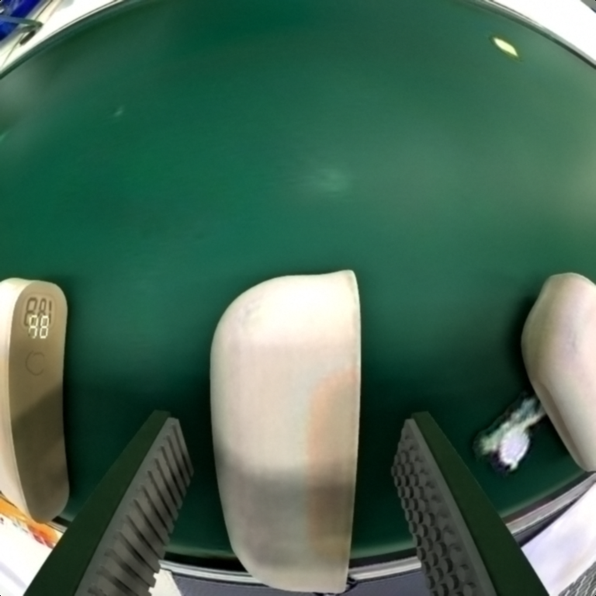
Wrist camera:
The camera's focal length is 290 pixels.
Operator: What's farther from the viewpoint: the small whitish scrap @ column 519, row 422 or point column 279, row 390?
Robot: small whitish scrap @ column 519, row 422
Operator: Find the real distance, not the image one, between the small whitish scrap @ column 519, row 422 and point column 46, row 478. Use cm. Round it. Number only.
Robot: 21
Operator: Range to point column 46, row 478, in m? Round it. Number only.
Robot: 0.07
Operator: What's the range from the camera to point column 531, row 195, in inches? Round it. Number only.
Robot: 4
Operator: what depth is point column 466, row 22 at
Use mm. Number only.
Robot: 115
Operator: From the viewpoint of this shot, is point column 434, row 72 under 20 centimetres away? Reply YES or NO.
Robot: YES
